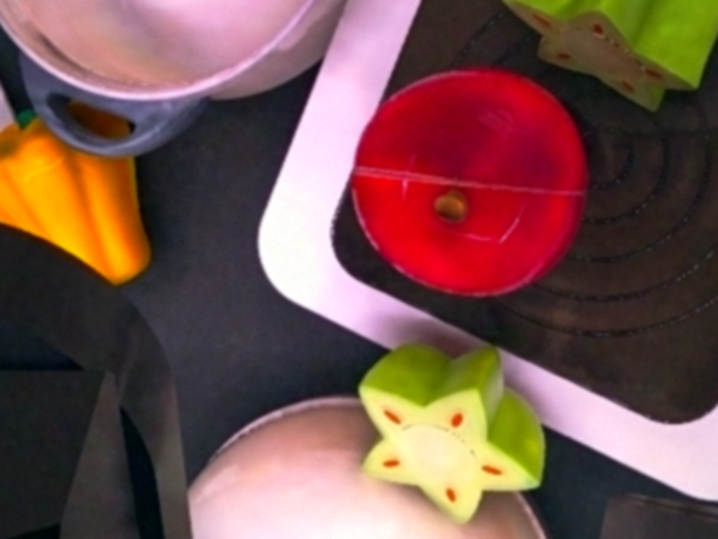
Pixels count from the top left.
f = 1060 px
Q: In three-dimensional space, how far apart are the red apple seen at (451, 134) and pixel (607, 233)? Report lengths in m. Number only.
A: 0.065
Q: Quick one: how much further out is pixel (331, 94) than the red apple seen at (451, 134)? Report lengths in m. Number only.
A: 0.063
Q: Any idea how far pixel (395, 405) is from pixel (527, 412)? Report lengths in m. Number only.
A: 0.037
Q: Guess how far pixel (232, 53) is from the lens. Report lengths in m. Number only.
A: 0.333
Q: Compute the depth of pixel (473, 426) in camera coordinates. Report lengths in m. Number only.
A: 0.257
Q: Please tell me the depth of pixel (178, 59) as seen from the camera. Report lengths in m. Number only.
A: 0.337
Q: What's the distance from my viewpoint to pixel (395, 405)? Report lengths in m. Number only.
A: 0.263
